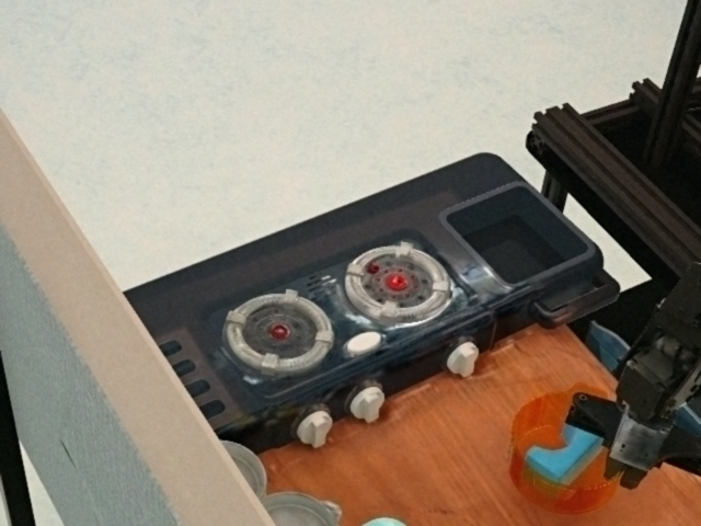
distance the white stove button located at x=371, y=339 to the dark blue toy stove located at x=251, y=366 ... 10 centimeters
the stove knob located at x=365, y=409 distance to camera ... 98 centimeters
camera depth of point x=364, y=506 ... 93 centimeters
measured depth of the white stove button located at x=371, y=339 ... 99 centimeters
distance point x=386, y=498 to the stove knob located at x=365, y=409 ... 7 centimeters
